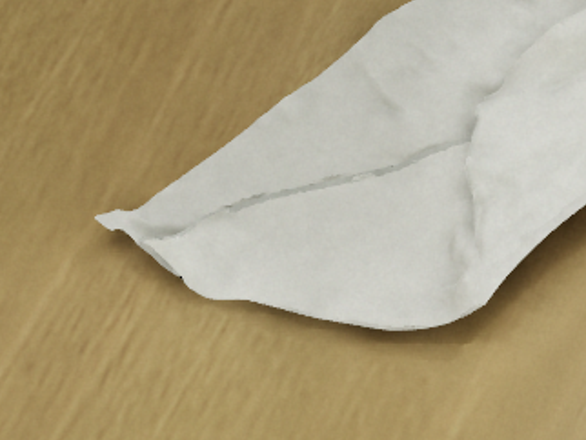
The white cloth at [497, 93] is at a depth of 47.2 in.
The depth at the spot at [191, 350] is 46.0 in.
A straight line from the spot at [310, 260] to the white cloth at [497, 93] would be 3.2 in long.
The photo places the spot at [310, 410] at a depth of 45.6 in.
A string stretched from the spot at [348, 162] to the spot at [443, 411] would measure 3.4 in.
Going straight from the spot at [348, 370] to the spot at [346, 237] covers 1.7 in.
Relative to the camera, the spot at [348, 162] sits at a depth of 47.0 in.
